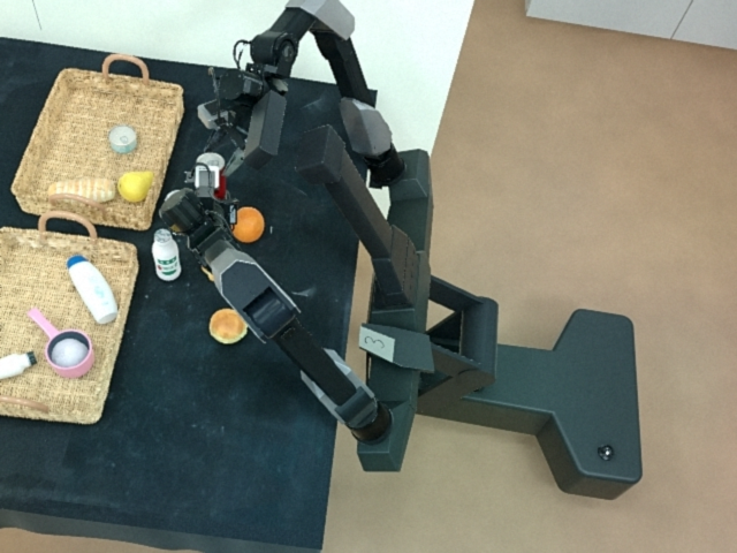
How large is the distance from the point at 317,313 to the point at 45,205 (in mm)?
619

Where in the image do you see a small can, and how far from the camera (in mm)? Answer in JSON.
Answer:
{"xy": [122, 137], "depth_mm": 1849}

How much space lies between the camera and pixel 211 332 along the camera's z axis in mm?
1643

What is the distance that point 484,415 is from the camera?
220.0cm

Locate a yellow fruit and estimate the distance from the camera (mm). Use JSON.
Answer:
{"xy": [138, 187], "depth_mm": 1750}

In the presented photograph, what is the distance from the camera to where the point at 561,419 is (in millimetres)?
2130

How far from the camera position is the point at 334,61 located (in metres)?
1.71

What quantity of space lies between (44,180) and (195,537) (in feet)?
2.81

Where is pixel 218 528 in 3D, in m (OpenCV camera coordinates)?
(-0.270, 0.452, 1.468)

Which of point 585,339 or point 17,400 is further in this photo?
point 585,339

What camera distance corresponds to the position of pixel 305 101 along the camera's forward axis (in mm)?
2022

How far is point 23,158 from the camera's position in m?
1.75

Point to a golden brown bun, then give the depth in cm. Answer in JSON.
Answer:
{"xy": [219, 326], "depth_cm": 162.6}

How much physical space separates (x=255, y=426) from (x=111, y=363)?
30.4 centimetres

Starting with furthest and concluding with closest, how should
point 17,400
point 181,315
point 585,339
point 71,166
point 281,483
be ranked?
1. point 585,339
2. point 71,166
3. point 181,315
4. point 281,483
5. point 17,400

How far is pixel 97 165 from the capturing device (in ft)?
6.04

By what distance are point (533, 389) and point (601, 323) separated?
30.6 cm

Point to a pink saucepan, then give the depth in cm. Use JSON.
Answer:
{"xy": [89, 361], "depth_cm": 156.0}

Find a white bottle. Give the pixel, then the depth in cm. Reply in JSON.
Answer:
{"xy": [97, 285], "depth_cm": 163.8}

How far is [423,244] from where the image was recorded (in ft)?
6.17

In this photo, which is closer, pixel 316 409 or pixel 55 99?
pixel 316 409

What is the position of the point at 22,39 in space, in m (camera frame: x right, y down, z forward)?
(-0.855, -0.585, 2.019)
